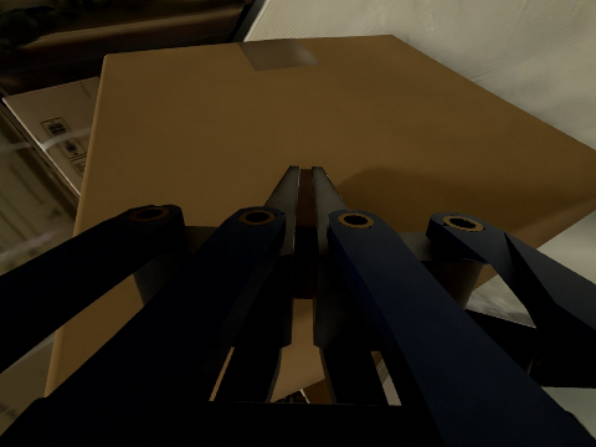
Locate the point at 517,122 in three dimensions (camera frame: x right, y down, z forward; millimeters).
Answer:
(153, -70, 163)

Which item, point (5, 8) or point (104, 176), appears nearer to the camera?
point (104, 176)

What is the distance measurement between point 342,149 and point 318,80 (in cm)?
8.6

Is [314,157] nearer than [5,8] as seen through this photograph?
Yes

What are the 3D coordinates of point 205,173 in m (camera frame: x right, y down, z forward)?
(-0.046, -0.026, 0.124)

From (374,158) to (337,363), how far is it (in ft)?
0.369

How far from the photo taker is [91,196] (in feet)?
0.371

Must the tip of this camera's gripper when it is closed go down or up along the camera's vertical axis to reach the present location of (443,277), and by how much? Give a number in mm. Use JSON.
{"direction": "down", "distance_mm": 22}

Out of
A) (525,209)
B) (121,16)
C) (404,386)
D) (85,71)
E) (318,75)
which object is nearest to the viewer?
(404,386)

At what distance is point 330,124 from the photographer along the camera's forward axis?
0.150 meters

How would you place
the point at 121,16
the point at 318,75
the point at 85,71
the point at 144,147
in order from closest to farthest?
1. the point at 144,147
2. the point at 318,75
3. the point at 121,16
4. the point at 85,71

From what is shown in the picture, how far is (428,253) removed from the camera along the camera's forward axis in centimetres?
4.0

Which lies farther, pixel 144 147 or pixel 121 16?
pixel 121 16

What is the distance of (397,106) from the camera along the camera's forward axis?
168mm

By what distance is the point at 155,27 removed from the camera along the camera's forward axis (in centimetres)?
101.2

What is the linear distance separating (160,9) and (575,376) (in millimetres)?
1947

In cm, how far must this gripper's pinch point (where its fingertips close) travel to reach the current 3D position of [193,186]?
5.6

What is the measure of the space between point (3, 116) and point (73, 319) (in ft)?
3.847

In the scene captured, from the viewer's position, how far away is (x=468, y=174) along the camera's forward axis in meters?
0.127

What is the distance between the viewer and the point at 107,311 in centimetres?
8.4

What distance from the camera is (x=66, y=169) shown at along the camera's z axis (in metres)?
0.863

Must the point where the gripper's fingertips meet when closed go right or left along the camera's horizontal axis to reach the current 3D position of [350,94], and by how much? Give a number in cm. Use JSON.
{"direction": "right", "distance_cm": 3.6}

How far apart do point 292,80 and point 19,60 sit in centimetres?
123.6

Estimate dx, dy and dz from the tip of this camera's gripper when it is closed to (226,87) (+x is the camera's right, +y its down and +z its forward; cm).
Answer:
(-5.4, -8.5, 7.4)

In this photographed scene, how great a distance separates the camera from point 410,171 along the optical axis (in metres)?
0.127

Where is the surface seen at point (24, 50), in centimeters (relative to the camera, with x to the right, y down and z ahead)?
(-89.7, -57.2, 82.5)

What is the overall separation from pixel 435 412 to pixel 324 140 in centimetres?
13.9
